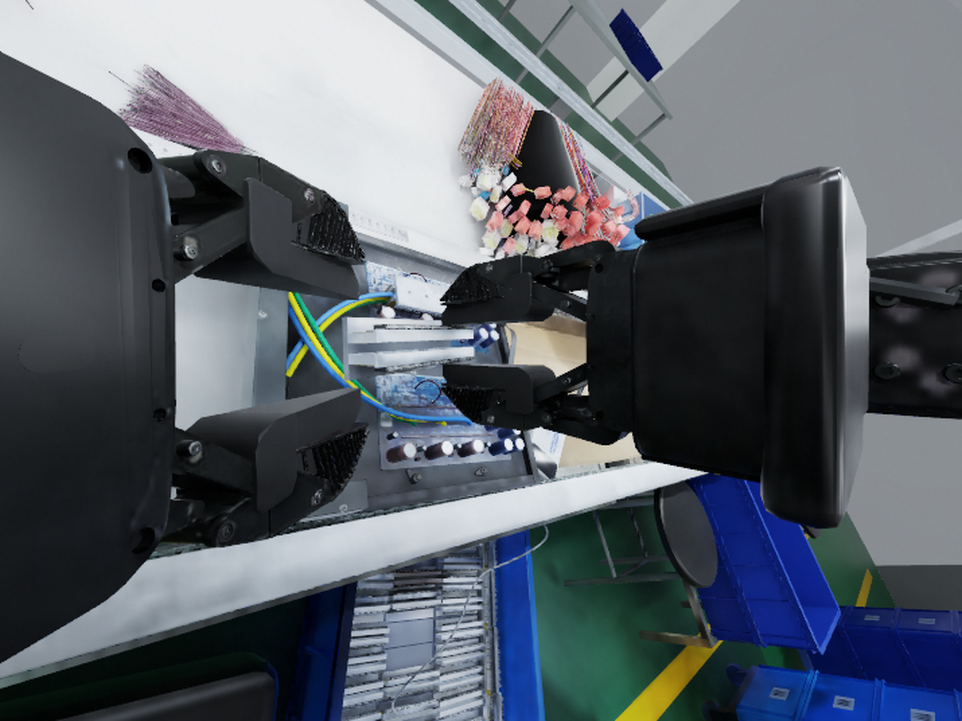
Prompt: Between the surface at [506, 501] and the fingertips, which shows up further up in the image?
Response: The fingertips.

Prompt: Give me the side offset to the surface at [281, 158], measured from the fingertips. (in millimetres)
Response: 204 left

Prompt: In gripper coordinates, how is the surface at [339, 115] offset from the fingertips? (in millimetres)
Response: 163 left, 296 up, 271 forward

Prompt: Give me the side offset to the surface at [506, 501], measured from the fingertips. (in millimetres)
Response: 61 right

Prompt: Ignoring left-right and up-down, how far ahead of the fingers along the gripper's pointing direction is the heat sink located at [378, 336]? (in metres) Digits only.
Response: 0.018

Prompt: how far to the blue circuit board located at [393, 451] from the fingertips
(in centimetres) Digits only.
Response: 16.4

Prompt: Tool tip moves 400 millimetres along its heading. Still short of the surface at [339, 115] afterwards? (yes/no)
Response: No.

